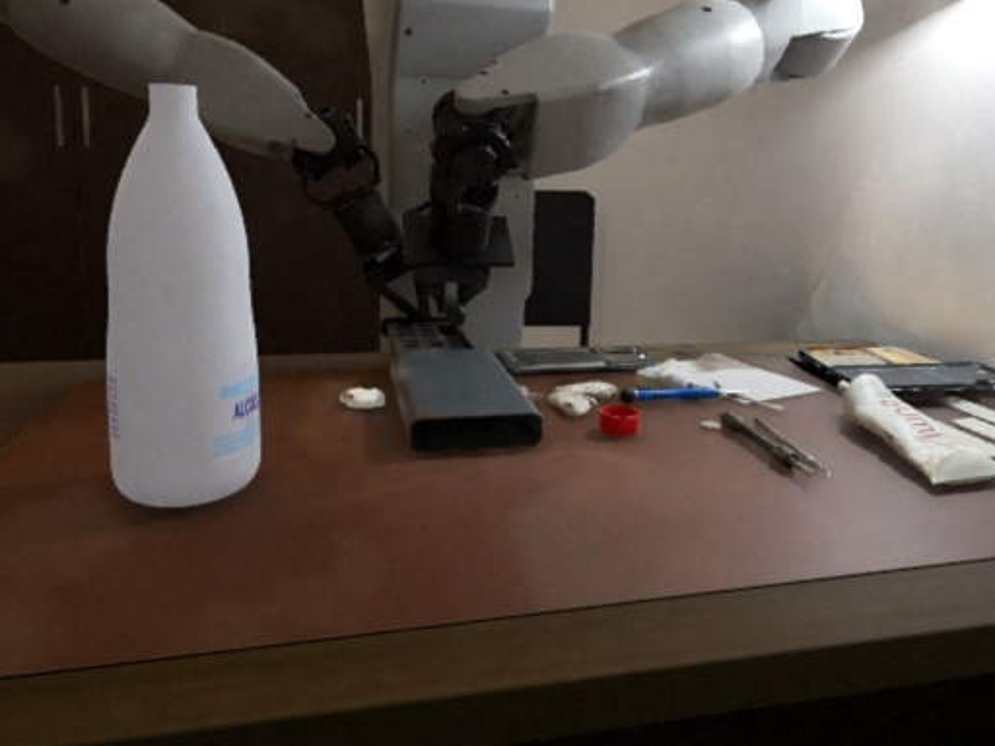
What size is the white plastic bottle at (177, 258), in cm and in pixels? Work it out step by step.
Physical size ≈ 23.9 cm
Edges: (171, 83), (186, 505)
Apparent size = √((186 − 171)² + (505 − 83)²) = 422 px
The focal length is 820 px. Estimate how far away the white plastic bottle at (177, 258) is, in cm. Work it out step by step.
Distance from the camera = focal length × physical size ÷ apparent size = 820 × 23.9 ÷ 422 = 46.4 cm
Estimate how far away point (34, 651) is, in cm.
34.0
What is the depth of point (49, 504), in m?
0.480
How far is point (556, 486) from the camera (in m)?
0.528
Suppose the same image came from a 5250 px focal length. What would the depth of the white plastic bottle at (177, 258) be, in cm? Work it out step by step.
Distance from the camera = focal length × physical size ÷ apparent size = 5250 × 23.9 ÷ 422 = 297.3 cm
